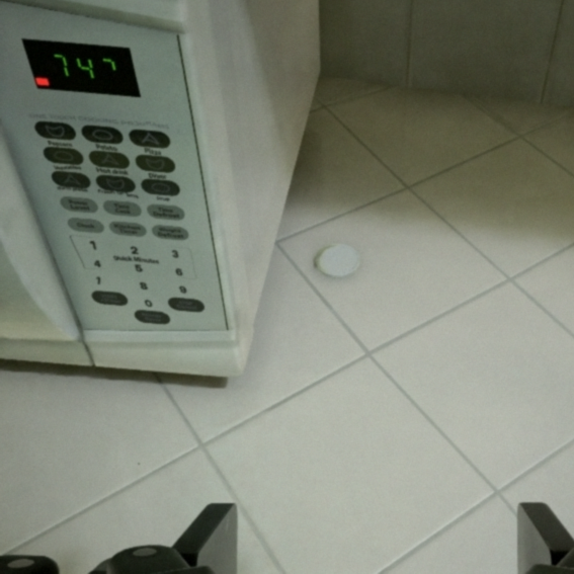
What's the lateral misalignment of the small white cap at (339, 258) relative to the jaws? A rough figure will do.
3 centimetres to the left.
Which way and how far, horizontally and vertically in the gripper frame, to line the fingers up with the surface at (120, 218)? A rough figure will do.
11 centimetres to the left; 9 centimetres up.
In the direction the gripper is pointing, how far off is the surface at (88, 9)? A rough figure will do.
~8 centimetres.
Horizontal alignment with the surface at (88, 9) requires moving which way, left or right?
Left.
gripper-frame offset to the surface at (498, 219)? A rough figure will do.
8 centimetres to the right; 11 centimetres up; 36 centimetres forward.
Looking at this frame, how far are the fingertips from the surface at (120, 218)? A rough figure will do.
~21 centimetres.
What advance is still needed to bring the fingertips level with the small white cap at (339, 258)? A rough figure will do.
~32 centimetres.
